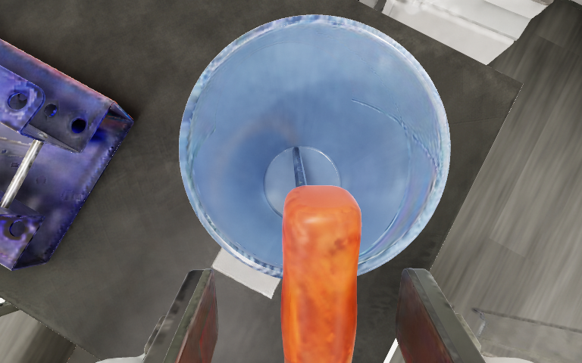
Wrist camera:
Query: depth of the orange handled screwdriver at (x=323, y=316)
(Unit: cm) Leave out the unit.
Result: 8.0
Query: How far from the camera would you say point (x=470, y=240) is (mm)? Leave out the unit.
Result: 1192
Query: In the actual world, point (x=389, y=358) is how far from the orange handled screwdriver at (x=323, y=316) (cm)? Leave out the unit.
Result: 121.6
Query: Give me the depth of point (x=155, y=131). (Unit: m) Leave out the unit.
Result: 0.255
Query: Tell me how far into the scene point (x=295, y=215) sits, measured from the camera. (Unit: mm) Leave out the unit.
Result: 73
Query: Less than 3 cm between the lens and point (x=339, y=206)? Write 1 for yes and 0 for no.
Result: 0
